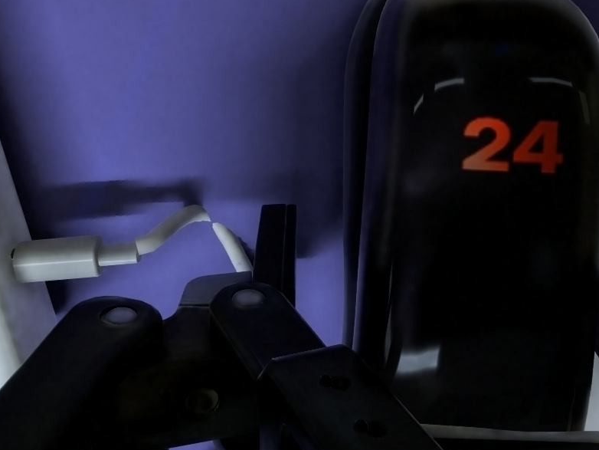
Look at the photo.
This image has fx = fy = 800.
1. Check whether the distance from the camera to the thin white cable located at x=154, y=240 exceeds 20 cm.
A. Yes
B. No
B
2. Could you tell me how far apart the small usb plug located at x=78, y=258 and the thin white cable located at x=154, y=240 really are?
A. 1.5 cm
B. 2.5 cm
A
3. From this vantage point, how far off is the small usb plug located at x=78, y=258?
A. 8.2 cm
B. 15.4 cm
B
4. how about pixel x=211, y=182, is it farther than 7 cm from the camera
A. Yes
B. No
A
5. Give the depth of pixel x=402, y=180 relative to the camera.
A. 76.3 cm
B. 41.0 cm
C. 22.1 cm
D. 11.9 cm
D
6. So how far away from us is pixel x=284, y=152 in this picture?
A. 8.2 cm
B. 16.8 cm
B
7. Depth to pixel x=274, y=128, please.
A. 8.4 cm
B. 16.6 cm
B
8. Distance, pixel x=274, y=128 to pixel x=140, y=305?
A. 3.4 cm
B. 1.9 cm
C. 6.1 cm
C
